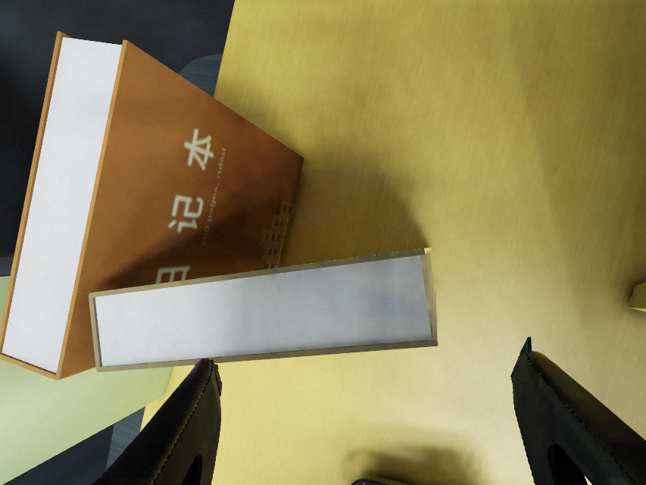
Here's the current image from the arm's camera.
the book at <249, 318> depth (from camera): 18.5 centimeters
farther object (pixel <55, 5> | pixel <314, 220>): pixel <55, 5>
greater camera distance (pixel <117, 425>, pixel <410, 164>): pixel <117, 425>
pixel <376, 246> z-depth: 43.6 centimeters
the book at <249, 318> to pixel <314, 220> dist: 27.6 centimeters
pixel <215, 35>-pixel <59, 412> closer to camera: pixel <59, 412>
